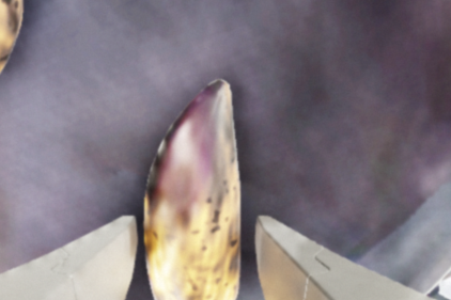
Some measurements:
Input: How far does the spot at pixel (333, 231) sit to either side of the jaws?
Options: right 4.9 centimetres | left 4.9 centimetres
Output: right 4.9 centimetres
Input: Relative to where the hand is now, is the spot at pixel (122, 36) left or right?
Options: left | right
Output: left
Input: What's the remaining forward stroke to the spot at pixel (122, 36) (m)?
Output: 0.010 metres
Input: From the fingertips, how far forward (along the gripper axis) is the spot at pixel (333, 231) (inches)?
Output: 0.5 inches
